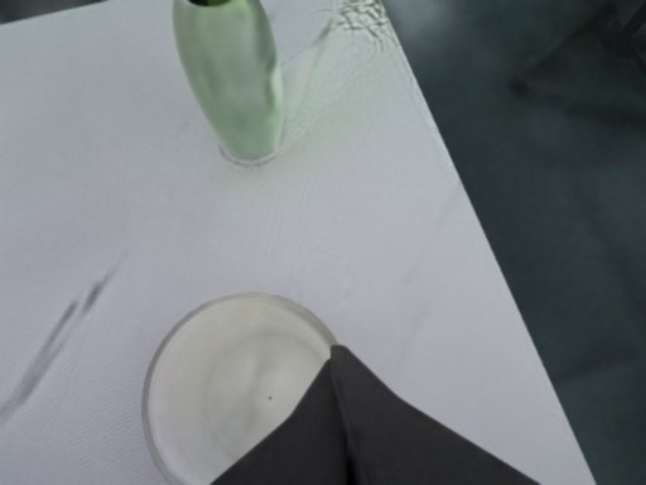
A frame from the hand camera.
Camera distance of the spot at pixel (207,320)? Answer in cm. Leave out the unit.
20.5
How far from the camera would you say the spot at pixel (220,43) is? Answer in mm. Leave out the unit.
219
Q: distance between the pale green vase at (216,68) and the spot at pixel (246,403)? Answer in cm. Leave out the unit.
18.3
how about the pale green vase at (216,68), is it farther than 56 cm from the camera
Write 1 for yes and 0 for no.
0
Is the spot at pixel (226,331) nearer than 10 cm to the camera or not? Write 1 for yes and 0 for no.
0
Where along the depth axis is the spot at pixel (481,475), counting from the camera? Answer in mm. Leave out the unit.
37
